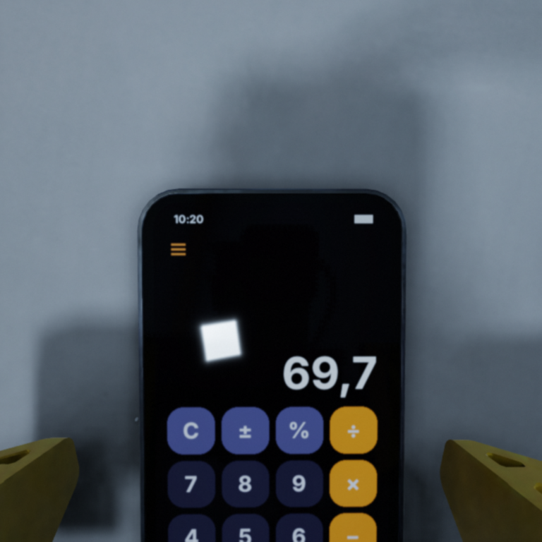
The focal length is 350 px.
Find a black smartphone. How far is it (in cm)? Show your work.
Location: (285, 389)
Edge pixels: (138, 365), (405, 365)
Size in the image = 405 - 138 = 267 px
Real size ~ 7.5 cm
Distance = focal length * real size / size in the image = 350 * 7.5 / 267 = 9.8 cm
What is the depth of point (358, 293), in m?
0.098
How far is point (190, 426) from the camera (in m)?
0.098
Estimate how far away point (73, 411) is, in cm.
10.9
